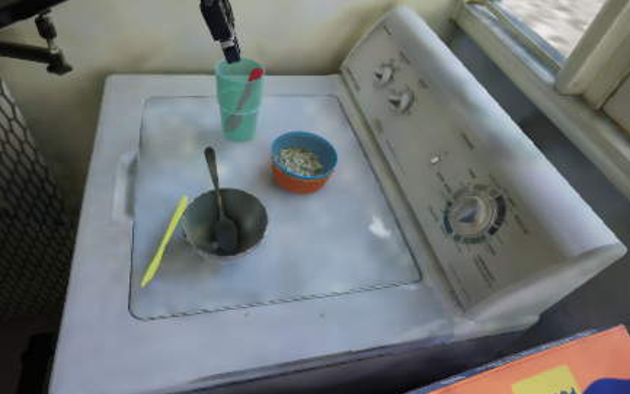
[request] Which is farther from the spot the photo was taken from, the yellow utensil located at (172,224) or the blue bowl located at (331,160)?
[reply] The blue bowl
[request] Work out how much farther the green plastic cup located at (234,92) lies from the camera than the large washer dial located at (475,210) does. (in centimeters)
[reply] About 8.9 centimeters
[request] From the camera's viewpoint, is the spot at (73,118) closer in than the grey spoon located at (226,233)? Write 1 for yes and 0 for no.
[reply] 0
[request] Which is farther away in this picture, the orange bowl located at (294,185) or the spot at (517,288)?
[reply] The orange bowl located at (294,185)
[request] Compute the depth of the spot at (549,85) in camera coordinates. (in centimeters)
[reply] About 76.3 centimeters
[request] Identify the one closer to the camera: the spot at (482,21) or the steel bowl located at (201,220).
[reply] The steel bowl located at (201,220)
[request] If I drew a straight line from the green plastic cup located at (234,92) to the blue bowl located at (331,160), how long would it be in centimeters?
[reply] About 20.7 centimeters
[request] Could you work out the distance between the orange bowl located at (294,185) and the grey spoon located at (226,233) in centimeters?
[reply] About 14.3 centimeters
